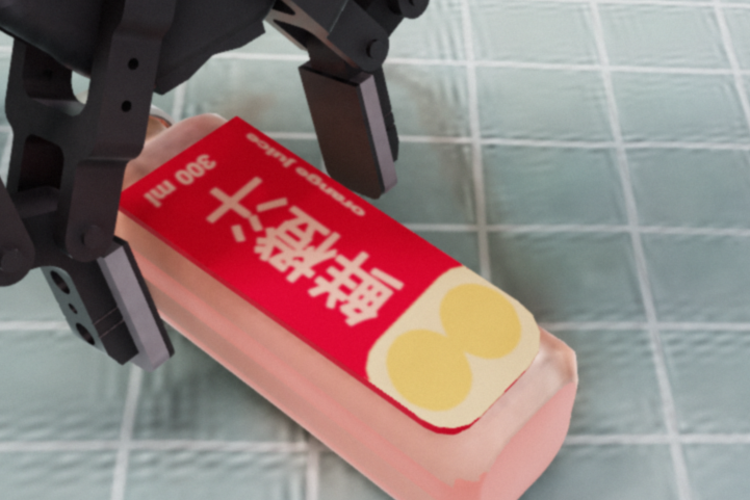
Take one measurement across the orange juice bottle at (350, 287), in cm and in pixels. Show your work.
Actual span ≈ 5.6 cm
Opposite edges: (265, 397), (400, 224)
Span in pixels = sqrt((400 - 265)^2 + (397 - 224)^2) = 219 px
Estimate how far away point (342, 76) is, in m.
0.322
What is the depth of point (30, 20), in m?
0.242
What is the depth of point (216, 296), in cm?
30.1
